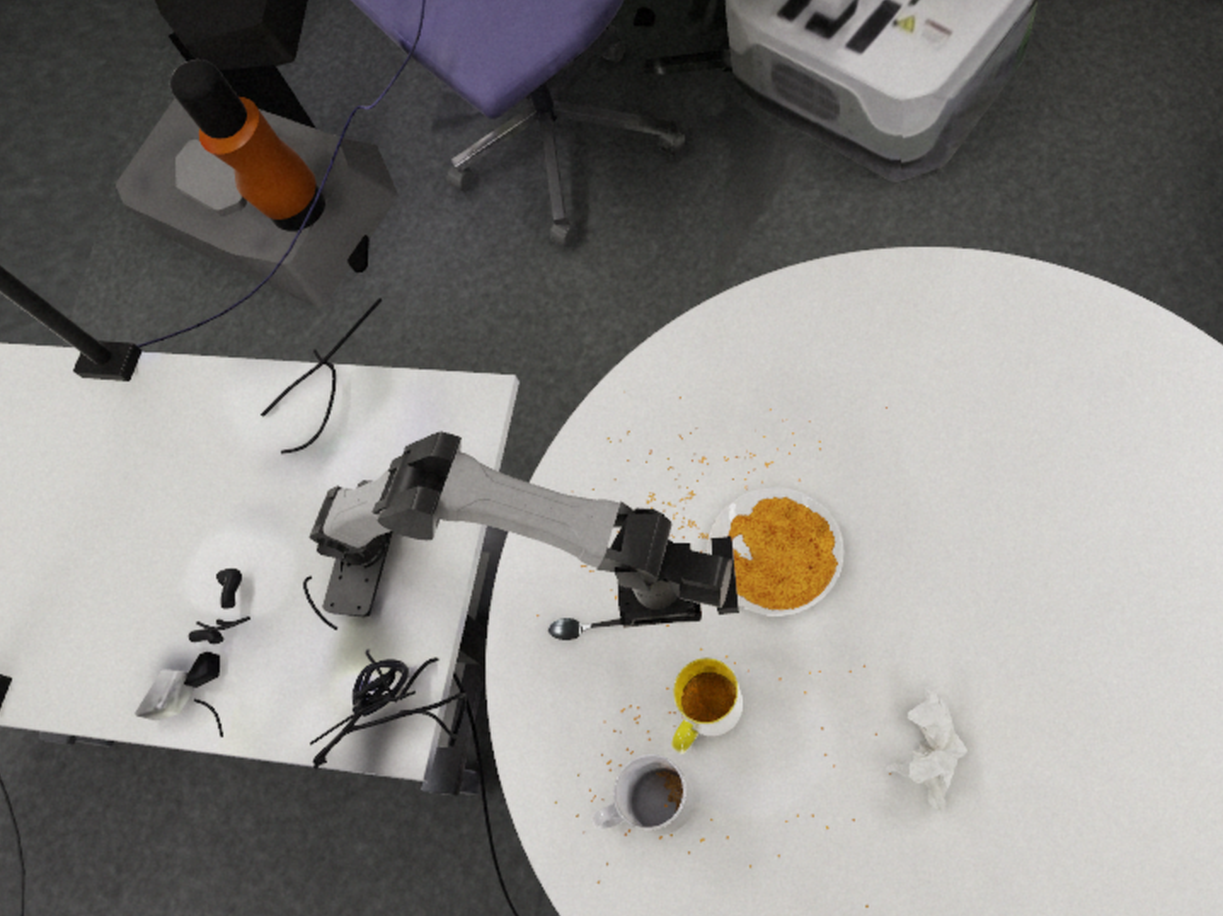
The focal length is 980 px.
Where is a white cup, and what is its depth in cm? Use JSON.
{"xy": [700, 688], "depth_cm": 126.4}
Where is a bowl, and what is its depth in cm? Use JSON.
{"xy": [740, 508], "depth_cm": 137.8}
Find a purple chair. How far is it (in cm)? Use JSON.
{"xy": [525, 12], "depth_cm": 202.7}
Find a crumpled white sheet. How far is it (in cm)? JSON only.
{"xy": [942, 746], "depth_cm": 121.6}
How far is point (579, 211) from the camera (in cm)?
250.8
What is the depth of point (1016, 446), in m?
1.379
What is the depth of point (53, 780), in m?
2.108
